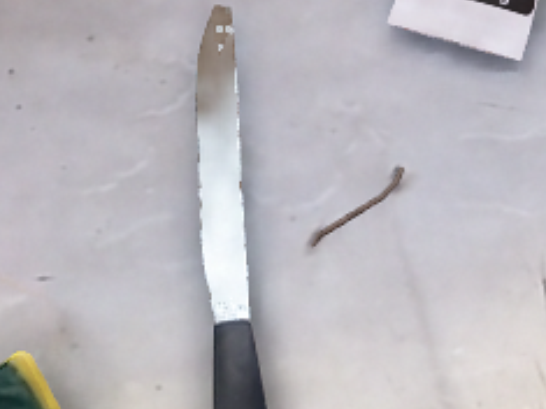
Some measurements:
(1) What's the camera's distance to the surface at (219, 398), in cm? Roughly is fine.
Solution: 32cm
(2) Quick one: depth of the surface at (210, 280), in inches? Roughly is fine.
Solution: 13in
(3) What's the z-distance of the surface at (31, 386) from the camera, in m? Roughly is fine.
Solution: 0.31m
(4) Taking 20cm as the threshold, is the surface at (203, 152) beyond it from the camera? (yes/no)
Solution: yes
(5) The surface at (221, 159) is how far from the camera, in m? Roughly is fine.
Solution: 0.35m
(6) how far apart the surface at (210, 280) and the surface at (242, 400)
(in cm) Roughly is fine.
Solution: 3cm
